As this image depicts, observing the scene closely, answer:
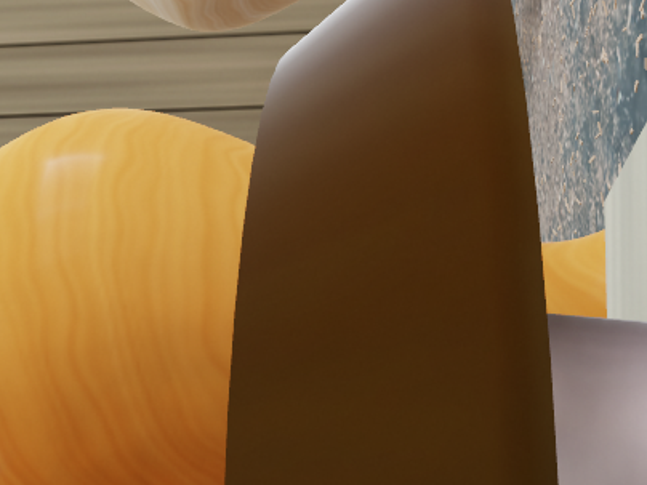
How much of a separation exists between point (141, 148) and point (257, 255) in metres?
0.614

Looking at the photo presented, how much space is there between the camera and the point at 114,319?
1.972 ft

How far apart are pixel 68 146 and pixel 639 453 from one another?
2.013 ft

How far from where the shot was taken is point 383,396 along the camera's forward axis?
6.3 cm

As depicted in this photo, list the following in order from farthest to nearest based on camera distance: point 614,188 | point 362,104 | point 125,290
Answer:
point 125,290 > point 614,188 > point 362,104

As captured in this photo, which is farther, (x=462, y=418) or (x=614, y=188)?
(x=614, y=188)

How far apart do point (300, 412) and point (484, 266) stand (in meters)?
0.018

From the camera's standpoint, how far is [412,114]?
0.073m

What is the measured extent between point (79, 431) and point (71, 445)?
0.013 meters

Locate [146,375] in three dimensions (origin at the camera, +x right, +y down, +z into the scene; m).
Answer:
(-0.119, 0.090, 0.604)

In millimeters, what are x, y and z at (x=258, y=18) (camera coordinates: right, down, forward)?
(-122, -420, 1712)

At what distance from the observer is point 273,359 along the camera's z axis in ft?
0.235

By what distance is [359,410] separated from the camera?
6.4cm

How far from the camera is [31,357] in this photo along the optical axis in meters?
0.597

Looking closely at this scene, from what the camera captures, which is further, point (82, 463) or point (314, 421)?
point (82, 463)

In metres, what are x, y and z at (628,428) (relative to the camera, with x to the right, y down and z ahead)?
(0.037, 0.023, 0.109)

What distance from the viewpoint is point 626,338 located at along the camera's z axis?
0.397 feet

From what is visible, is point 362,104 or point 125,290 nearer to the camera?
point 362,104

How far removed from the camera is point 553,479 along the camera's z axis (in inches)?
2.17

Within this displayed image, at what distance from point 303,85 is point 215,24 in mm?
1645

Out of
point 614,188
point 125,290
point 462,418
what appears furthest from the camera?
point 125,290

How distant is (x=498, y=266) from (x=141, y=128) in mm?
662

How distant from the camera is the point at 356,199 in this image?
0.073 metres
